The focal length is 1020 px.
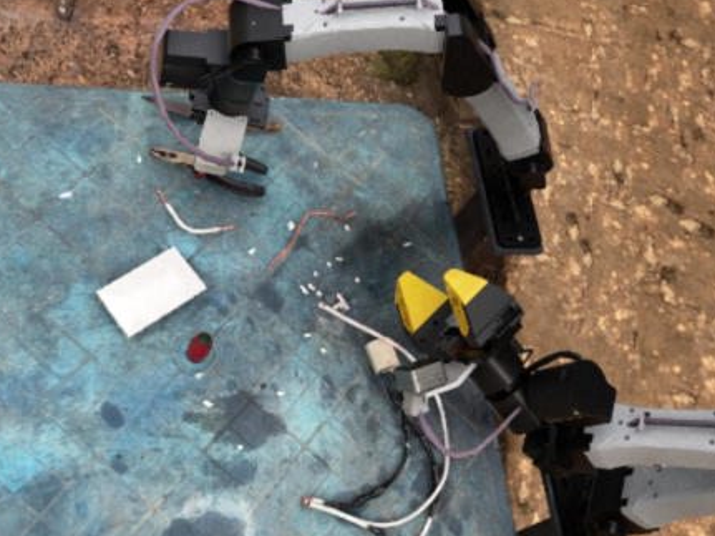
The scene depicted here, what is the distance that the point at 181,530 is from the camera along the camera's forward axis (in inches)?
47.28

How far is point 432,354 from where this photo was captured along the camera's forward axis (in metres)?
1.109

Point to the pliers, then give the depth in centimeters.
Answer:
[223, 180], 139.5 centimeters

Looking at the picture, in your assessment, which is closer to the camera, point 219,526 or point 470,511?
point 219,526

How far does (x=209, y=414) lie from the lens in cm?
127.0

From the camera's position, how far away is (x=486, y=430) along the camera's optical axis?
138.4 cm

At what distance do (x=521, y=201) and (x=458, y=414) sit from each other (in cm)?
34.4

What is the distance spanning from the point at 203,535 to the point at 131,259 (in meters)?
0.363

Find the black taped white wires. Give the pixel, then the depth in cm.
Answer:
(403, 420), 133.8 cm

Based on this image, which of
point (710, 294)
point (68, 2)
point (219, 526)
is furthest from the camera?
point (68, 2)

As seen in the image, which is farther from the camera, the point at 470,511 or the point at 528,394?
the point at 470,511

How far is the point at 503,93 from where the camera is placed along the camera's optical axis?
1271 millimetres

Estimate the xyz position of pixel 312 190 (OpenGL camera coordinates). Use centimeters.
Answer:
(-6.4, 11.1, -145.5)

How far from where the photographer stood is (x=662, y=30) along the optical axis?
2475 mm

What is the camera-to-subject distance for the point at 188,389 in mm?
1275

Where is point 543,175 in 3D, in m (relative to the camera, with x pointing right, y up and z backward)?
(0.256, 0.128, -1.421)

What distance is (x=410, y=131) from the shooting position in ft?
5.097

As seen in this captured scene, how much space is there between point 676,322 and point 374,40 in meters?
1.210

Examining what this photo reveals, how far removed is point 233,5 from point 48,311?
439mm

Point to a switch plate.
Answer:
(126, 296)
